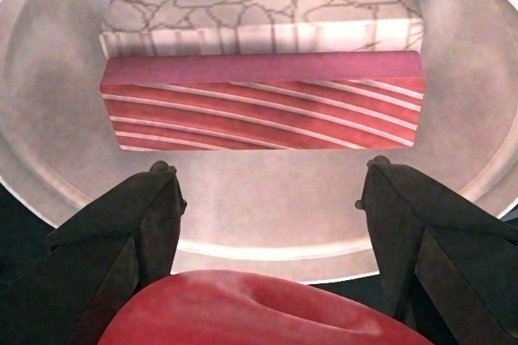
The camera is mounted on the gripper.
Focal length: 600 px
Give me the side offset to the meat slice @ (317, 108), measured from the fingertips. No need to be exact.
0.01 metres right
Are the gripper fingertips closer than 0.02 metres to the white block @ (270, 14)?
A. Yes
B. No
B
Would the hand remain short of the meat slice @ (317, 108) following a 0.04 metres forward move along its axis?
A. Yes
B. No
B
